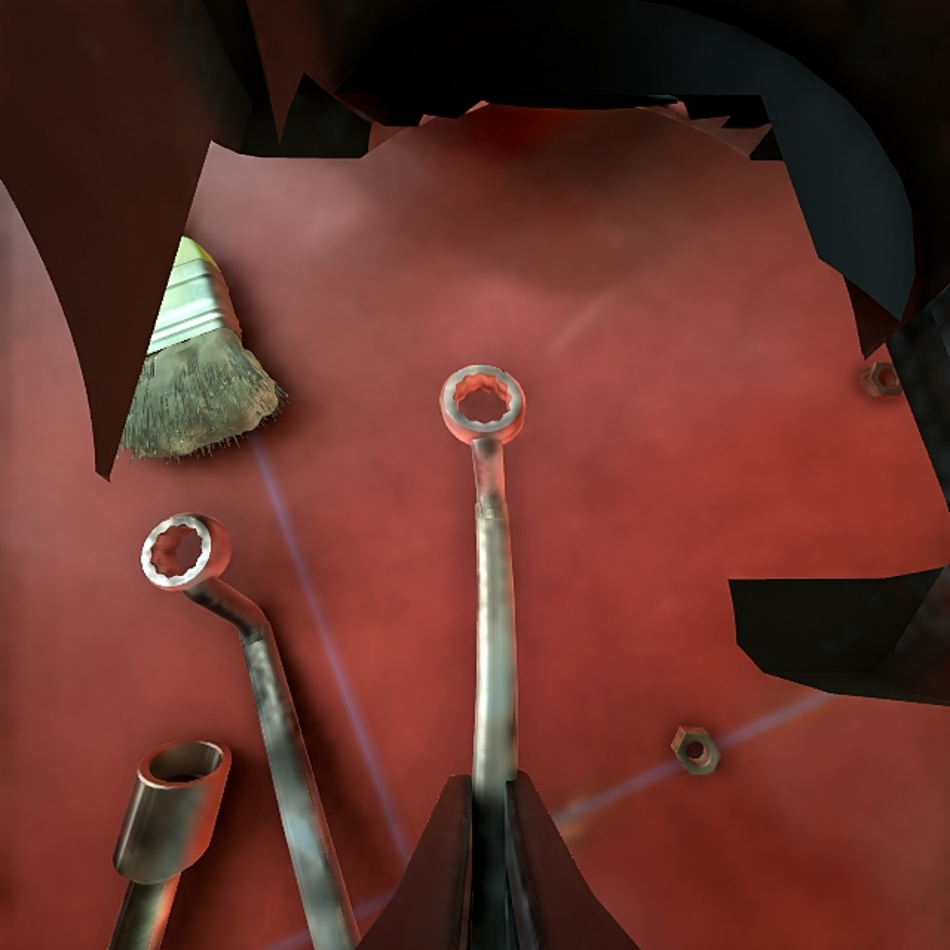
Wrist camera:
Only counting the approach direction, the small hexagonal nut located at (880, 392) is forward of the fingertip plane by 0.049 m.
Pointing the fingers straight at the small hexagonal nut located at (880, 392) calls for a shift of 0.119 m right and 0.086 m up.
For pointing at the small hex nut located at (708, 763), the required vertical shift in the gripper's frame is down.
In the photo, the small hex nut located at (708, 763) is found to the right of the gripper.
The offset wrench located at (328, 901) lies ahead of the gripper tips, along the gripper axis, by 0.009 m.
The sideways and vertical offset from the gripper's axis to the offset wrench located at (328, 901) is 0.038 m left and 0.038 m down.
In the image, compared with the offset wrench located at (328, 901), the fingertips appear higher.
